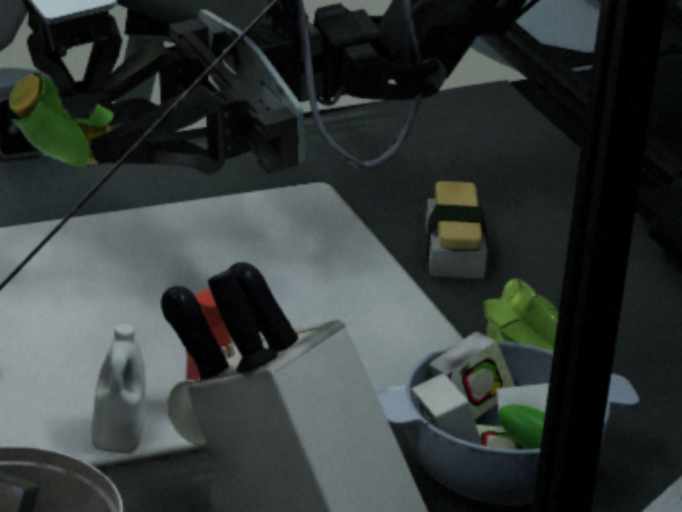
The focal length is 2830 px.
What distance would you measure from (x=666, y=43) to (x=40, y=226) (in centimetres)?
57.5

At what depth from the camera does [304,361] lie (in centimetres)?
152.0

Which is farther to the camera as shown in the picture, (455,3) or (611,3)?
(455,3)

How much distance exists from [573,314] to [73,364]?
54.7 cm

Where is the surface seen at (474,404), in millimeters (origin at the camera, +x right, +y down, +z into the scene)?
(79, 88, 1674)

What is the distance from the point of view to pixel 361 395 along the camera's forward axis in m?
1.55

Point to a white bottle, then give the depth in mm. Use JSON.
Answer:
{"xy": [127, 395], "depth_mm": 1635}

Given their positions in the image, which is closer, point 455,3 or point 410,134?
point 455,3

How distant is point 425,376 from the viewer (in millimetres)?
1678

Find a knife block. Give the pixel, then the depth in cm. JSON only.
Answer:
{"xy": [315, 417], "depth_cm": 151.8}

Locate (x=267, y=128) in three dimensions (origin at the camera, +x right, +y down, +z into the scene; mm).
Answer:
(-45, -78, 1728)

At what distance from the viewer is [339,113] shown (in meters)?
2.06

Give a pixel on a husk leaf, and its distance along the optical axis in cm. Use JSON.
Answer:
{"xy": [38, 126], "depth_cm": 172.4}

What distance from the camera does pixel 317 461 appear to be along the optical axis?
4.960ft

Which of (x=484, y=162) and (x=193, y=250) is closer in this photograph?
(x=193, y=250)

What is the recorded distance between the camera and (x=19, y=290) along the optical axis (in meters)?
1.80

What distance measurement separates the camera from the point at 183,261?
185.0 cm

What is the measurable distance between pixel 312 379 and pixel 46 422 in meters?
0.22

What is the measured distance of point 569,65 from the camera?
215.8 centimetres

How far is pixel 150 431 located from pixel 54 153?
19.1cm
